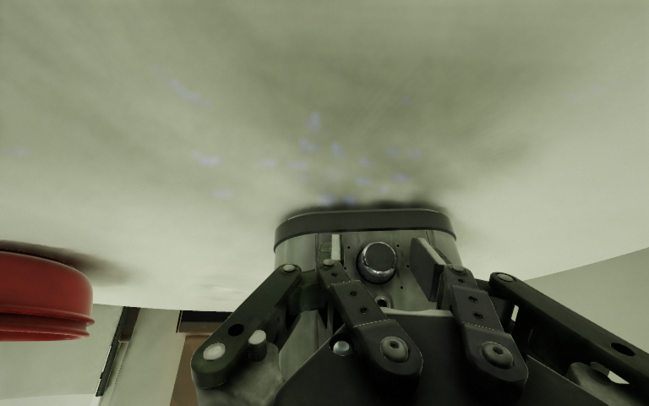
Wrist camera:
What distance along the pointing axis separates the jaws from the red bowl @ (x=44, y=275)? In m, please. ~0.046 m.
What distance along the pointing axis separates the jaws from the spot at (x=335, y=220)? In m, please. ~0.019 m.
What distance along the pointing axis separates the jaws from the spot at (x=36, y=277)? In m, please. ~0.040 m.
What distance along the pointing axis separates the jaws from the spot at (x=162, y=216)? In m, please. ~0.030 m.
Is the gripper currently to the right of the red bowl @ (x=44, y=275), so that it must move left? Yes.
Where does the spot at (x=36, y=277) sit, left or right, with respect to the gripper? Left.
